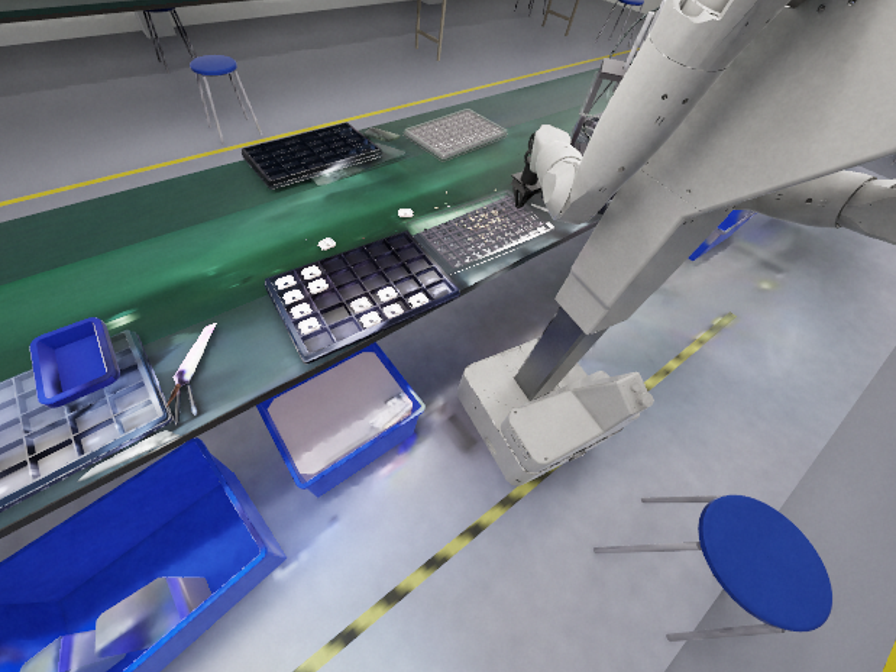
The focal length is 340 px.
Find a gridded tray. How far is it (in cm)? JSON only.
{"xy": [445, 261], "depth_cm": 105.5}
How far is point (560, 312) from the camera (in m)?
1.078
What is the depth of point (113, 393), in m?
0.761
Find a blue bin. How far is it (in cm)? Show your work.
Pixel: (359, 462)
Edge pixels: (281, 454), (409, 386)
Apparent span = √((409 − 281)² + (454 − 386)²) = 145 px
True span ≈ 51.9 cm
Distance from the camera = focal length × true span ÷ apparent span = 340 × 51.9 ÷ 145 = 121.7 cm
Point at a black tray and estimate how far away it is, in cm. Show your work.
Pixel: (384, 271)
Edge pixels: (284, 321), (431, 257)
Apparent span = √((431 − 284)² + (321 − 257)²) = 160 px
True span ≈ 47.1 cm
Distance from the camera = focal length × true span ÷ apparent span = 340 × 47.1 ÷ 160 = 100.1 cm
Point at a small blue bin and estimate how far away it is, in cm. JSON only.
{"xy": [57, 368], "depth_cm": 76.5}
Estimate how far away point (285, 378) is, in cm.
82.3
